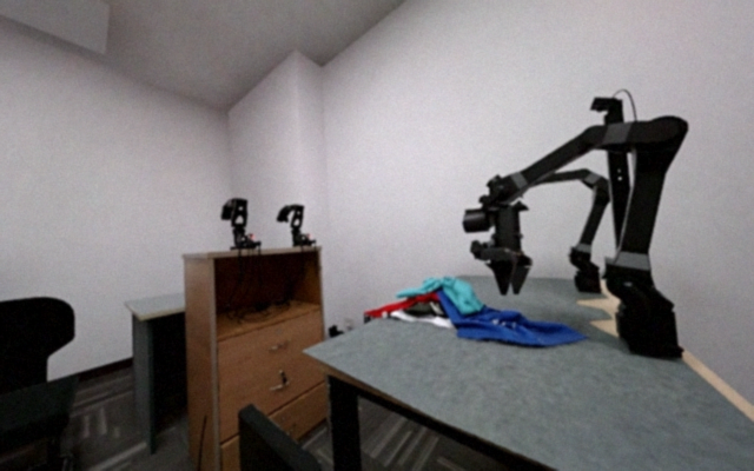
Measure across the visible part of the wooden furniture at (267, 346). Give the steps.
Physical size ~ 20.6 cm
Opposite edges: (261, 327), (274, 367)
Apparent size = sqrt((274 - 261)**2 + (367 - 327)**2) = 42 px
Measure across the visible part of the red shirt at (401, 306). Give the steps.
Physical size ~ 20.8 cm
Opposite edges: (371, 316), (437, 296)
Apparent size = sqrt((437 - 371)**2 + (316 - 296)**2) = 69 px
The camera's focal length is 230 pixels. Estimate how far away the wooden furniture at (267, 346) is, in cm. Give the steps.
Depth = focal length * physical size / apparent size = 230 * 20.6 / 42 = 112.8 cm
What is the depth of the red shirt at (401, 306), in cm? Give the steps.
Depth = focal length * physical size / apparent size = 230 * 20.8 / 69 = 69.3 cm
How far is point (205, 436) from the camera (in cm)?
95.8
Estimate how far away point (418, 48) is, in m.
1.63
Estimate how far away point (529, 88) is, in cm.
122.9
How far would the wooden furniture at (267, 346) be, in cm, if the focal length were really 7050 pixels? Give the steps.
Depth = focal length * physical size / apparent size = 7050 * 20.6 / 42 = 3457.9 cm
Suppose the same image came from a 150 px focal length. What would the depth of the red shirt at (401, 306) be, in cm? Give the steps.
Depth = focal length * physical size / apparent size = 150 * 20.8 / 69 = 45.2 cm
